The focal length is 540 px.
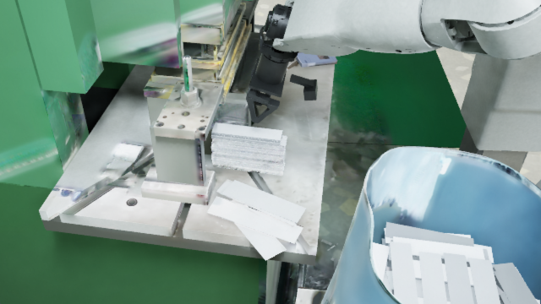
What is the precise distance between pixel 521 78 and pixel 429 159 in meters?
0.361

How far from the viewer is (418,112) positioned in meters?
2.772

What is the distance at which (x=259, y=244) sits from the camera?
41.86 inches

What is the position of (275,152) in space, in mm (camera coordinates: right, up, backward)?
(10, -1, -1185)

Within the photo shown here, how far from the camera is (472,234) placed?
0.987 metres

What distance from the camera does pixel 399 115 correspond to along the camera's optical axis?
9.023ft

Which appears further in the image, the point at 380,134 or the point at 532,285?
the point at 380,134

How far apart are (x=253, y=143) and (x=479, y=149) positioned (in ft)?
1.797

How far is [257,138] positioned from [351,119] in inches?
63.41

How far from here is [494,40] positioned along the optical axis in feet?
2.180

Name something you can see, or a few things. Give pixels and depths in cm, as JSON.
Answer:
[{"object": "loose grey strips", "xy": [242, 189], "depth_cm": 117.8}]

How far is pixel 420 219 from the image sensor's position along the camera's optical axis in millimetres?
1016

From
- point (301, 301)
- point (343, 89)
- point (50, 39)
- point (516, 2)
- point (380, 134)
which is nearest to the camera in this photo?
point (516, 2)

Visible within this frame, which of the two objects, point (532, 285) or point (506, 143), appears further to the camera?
point (506, 143)

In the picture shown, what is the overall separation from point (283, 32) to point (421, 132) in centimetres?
181.0

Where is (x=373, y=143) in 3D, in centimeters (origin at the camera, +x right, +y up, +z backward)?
(48.7, 4.2, -256.7)

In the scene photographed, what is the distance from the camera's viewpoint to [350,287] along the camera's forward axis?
785mm

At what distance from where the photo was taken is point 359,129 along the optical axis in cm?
264.7
